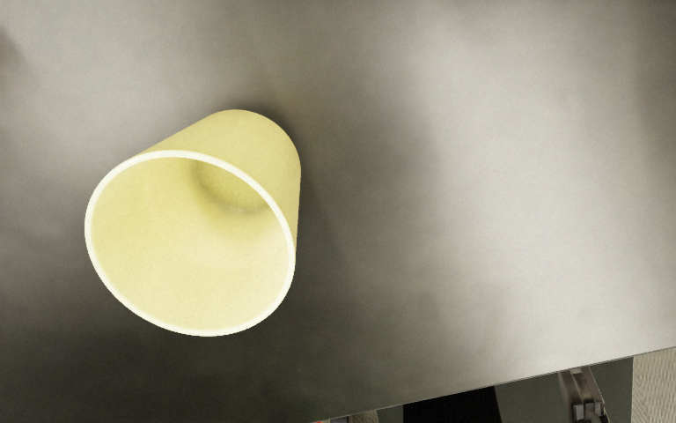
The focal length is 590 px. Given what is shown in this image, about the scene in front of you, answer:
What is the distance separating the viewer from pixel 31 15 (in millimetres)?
267

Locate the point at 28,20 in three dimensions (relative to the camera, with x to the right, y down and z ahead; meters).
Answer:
(-0.140, -0.086, 0.269)

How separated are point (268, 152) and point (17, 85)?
14.0 centimetres

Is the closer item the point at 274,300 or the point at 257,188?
the point at 257,188

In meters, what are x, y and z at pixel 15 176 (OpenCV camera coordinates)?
(-0.166, -0.018, 0.306)

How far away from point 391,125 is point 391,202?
0.129 ft

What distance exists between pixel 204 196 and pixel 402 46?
0.391 feet

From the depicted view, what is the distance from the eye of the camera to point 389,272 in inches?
12.19

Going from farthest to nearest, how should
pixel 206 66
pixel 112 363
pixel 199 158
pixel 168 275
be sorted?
pixel 112 363
pixel 206 66
pixel 168 275
pixel 199 158

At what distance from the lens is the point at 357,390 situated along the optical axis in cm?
34.9

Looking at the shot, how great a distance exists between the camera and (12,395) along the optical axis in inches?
14.94

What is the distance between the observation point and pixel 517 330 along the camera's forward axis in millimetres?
318

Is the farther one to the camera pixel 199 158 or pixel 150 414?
pixel 150 414

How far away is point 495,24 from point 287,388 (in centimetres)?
23.2

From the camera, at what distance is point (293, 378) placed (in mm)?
349

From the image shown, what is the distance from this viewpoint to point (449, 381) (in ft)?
1.110

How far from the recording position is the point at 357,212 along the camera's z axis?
29.6cm
